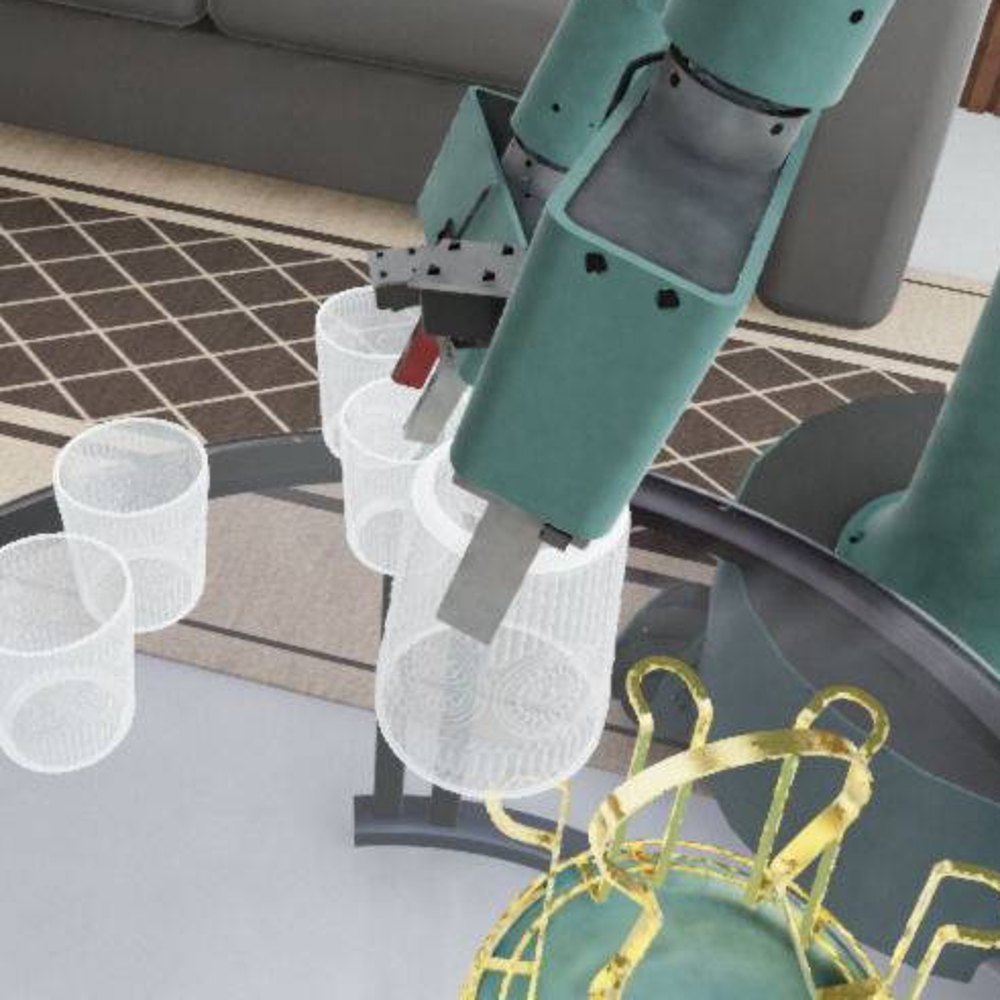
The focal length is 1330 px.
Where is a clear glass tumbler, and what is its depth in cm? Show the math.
Position in the image: (58, 667)
Edge pixels: (45, 534), (45, 771)
Apparent size = 771 − 534 = 237 px
Actual size ≈ 11.6 cm
Distance = focal length × actual size / apparent size = 1330 × 11.6 / 237 = 65.1 cm
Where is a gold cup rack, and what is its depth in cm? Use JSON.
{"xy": [815, 923], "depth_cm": 59.8}
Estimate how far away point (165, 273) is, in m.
1.792
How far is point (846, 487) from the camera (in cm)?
116.4
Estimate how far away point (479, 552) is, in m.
0.362
